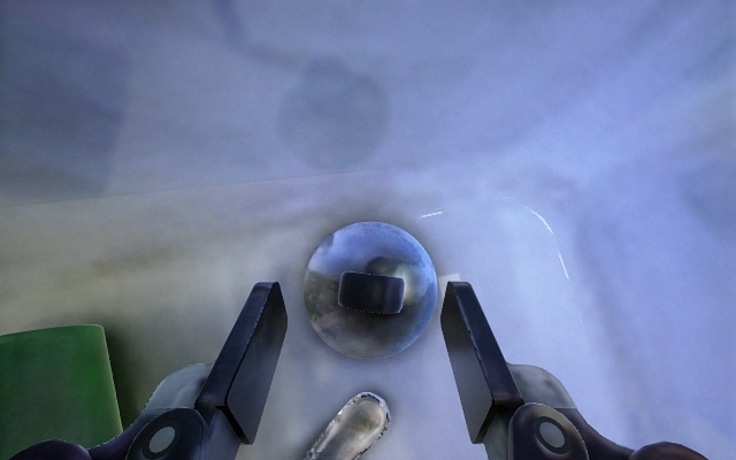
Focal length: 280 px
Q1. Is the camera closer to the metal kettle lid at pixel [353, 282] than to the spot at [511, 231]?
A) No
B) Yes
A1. B

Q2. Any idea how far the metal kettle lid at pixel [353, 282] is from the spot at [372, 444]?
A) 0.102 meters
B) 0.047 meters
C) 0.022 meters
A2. A

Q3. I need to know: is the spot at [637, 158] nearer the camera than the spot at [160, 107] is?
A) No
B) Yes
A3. A

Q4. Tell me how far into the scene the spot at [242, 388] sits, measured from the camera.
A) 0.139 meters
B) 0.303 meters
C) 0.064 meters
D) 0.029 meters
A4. C

